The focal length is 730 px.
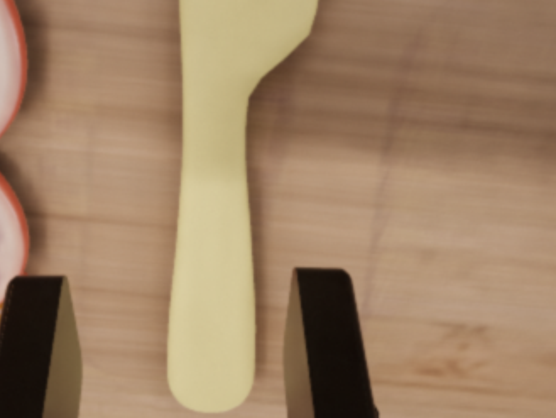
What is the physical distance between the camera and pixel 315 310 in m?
0.092

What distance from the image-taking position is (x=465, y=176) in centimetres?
14.8

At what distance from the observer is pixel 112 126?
0.438 feet

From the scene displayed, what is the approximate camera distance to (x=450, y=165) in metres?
0.146

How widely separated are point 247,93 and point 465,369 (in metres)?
0.103

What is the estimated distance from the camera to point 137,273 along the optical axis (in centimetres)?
16.0

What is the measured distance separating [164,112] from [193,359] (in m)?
0.063

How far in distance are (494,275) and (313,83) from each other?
0.218 ft

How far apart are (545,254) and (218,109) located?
8.2 cm

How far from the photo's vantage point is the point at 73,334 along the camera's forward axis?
0.324 feet

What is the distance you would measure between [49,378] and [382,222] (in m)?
0.089

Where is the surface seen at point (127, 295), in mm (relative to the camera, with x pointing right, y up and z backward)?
(-35, -20, -165)

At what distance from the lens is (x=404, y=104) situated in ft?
0.444

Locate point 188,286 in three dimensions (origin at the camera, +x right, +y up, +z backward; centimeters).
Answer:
(-1.9, -1.6, -15.3)

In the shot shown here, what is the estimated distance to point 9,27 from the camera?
11.2cm

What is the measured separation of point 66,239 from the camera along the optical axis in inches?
5.98

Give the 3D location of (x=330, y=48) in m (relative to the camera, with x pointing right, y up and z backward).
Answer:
(0.009, 0.028, -0.126)
